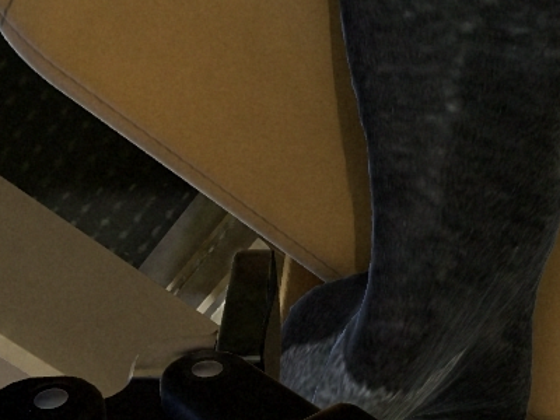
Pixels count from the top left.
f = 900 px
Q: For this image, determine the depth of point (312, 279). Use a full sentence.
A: In this image, the depth of point (312, 279) is roughly 47.9 centimeters.
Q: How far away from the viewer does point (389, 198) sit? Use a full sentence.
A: The range from the camera to point (389, 198) is 18.5 centimeters.
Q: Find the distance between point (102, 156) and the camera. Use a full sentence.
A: Point (102, 156) appears at a camera distance of 98.1 centimeters.
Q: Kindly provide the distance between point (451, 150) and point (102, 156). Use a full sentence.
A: Point (451, 150) and point (102, 156) sit about 82.4 centimeters from each other.
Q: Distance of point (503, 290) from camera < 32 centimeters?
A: yep
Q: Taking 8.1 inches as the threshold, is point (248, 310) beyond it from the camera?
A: nope
